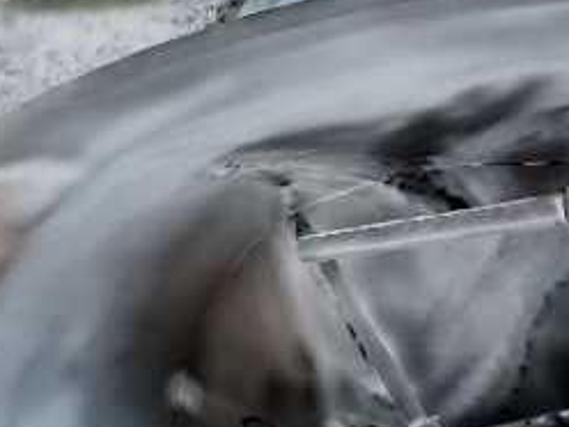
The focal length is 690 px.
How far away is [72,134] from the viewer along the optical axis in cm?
7.7

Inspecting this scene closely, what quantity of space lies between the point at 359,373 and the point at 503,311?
0.030 m

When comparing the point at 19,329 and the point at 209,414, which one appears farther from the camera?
the point at 209,414

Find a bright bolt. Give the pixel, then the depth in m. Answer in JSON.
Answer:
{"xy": [519, 216], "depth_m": 0.114}

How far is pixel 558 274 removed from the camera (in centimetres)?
11.7

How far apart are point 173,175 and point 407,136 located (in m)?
0.041

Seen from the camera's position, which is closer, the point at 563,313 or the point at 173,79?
the point at 173,79

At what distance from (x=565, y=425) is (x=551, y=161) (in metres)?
0.044

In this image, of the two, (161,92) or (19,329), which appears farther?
(19,329)

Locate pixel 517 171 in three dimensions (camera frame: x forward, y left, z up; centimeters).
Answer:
(12.1, -4.1, 0.8)

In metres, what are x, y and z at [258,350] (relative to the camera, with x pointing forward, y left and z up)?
(0.144, 0.006, -0.028)

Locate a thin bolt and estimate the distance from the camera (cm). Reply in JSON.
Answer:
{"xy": [398, 384], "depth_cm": 12.7}

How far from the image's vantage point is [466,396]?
0.124 metres

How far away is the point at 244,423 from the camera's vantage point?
0.147 meters

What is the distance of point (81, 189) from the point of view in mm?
92

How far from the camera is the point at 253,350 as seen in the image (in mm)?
145

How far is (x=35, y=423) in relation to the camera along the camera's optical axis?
0.426 feet

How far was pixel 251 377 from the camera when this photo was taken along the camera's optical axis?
0.476 ft
